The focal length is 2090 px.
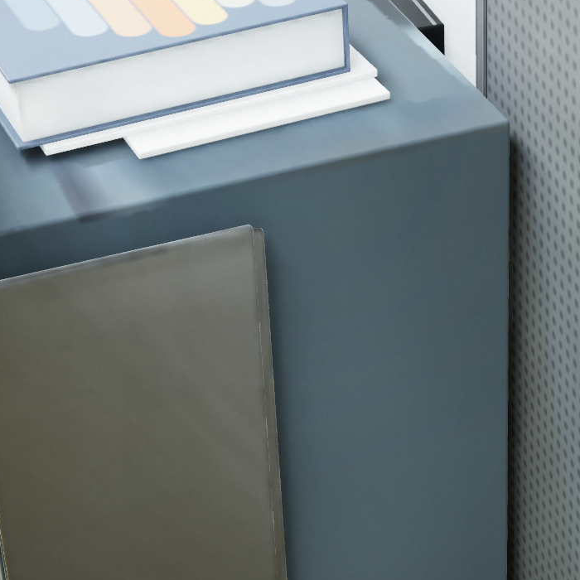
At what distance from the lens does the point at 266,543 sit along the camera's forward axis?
118.8cm

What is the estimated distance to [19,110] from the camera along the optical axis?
3.613 ft

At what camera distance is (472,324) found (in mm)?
1192

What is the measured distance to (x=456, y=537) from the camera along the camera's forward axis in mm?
1270

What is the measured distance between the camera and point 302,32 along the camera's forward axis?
3.760ft

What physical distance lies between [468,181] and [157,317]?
0.625 feet

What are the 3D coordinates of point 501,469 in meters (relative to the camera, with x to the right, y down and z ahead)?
(0.127, 0.108, 1.255)

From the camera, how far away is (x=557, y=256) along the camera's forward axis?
1.136 m

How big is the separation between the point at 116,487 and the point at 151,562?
59 millimetres

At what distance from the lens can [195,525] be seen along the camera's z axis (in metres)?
1.164

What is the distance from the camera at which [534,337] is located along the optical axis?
1.198 metres

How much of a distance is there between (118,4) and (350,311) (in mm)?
215

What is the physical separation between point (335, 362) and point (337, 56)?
0.561ft

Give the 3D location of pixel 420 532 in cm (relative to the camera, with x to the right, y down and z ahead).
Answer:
(7.9, 14.6, 125.8)

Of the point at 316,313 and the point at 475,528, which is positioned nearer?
the point at 316,313

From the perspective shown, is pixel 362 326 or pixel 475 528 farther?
pixel 475 528

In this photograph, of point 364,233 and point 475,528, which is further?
point 475,528
